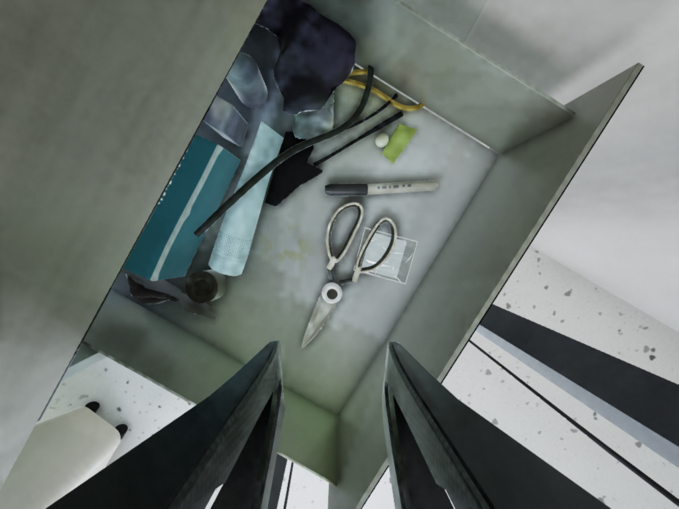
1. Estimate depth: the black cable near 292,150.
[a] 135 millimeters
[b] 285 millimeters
b
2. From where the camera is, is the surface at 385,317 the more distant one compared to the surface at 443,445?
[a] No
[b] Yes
b
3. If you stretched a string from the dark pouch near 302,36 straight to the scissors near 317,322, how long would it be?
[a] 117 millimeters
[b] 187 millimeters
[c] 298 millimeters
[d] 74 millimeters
c
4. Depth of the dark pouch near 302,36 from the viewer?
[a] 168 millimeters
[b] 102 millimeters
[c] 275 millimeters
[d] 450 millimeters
c
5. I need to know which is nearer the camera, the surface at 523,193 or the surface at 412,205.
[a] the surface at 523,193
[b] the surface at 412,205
a
